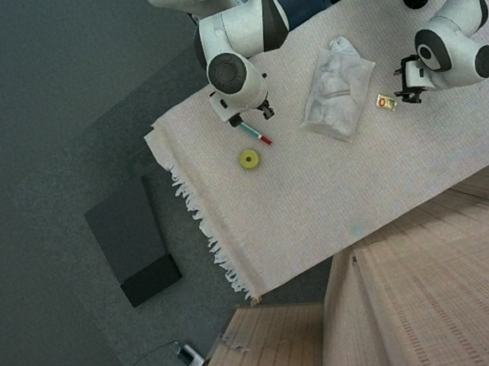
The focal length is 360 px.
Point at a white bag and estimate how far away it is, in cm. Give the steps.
Location: (335, 117)
Edges: (326, 134), (348, 53)
Apparent size = sqrt((348 - 326)**2 + (134 - 53)**2) = 84 px
True size ~ 27.0 cm
Depth = focal length * true size / apparent size = 360 * 27.0 / 84 = 115.7 cm
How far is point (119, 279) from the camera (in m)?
2.027
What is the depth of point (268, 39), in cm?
67.5
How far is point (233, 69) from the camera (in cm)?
63.2
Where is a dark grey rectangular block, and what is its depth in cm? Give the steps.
Location: (130, 230)
Edges: (112, 193), (149, 265)
Apparent size = sqrt((149 - 112)**2 + (265 - 193)**2) = 81 px
True size ~ 45.2 cm
Depth = focal length * true size / apparent size = 360 * 45.2 / 81 = 200.9 cm
